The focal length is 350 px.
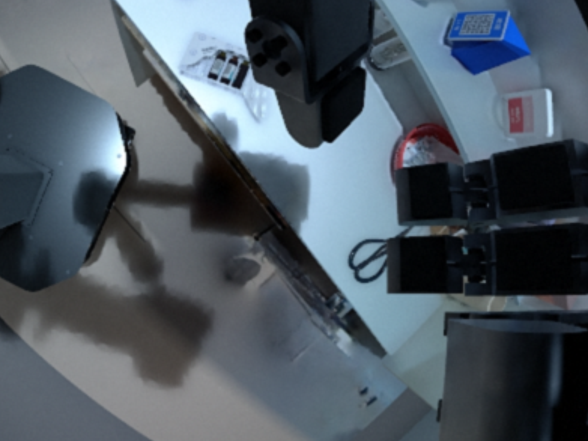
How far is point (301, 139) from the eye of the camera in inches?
4.79

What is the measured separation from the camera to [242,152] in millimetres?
613

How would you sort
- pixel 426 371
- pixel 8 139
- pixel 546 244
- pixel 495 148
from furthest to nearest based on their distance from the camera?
1. pixel 8 139
2. pixel 426 371
3. pixel 495 148
4. pixel 546 244

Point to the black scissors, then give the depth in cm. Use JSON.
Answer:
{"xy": [379, 253], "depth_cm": 73.6}

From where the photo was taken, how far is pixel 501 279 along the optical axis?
10.7 centimetres

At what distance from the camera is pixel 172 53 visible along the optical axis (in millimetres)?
542

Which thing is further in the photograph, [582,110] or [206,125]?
[206,125]

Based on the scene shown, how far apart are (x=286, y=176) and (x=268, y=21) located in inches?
22.53

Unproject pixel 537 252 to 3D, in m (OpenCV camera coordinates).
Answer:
(0.082, 0.008, 0.099)

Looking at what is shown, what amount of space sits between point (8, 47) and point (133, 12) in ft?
3.56

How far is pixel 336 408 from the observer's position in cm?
178.6

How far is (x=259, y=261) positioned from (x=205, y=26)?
1093 millimetres

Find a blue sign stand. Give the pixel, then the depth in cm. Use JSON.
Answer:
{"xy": [487, 35], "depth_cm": 41.4}

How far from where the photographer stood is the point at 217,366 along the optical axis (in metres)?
1.50

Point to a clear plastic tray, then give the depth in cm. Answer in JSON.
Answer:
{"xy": [251, 88], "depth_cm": 58.1}

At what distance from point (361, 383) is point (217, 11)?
1.89 meters

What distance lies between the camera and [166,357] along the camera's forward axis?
1.41 meters

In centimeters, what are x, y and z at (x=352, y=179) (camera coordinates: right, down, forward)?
(11.7, -8.3, 69.6)

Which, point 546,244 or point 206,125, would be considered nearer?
point 546,244

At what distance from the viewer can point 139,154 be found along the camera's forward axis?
50.25 inches
